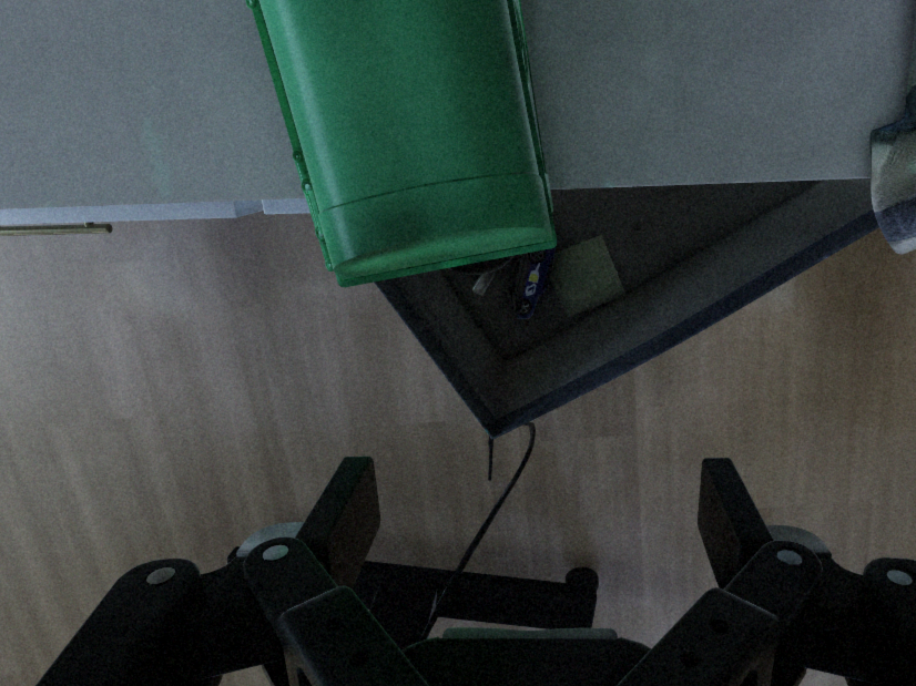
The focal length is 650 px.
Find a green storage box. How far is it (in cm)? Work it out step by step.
Pixel: (441, 121)
Edges: (265, 54), (519, 2)
Span in pixels = √((519 − 265)² + (54 − 2)²) = 259 px
True span ≈ 7.9 cm
Distance from the camera = focal length × true span / span in pixels = 650 × 7.9 / 259 = 19.8 cm
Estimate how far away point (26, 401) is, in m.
0.983
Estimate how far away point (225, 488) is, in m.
1.026
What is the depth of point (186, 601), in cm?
11.7
